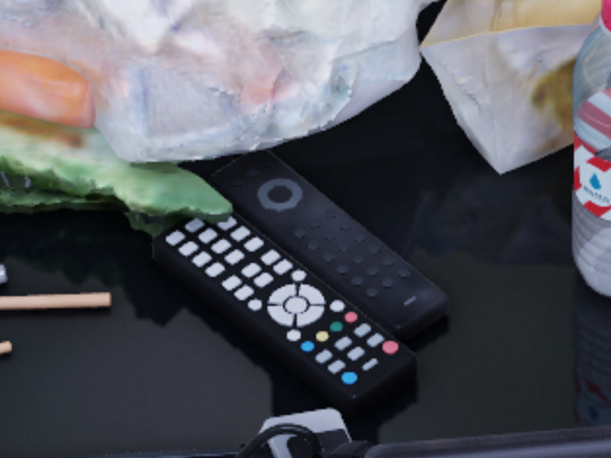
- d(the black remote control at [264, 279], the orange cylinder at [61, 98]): 0.16 m.
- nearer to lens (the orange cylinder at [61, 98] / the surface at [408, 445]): The surface at [408, 445].
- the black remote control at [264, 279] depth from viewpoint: 2.77 m.
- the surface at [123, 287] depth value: 2.80 m.
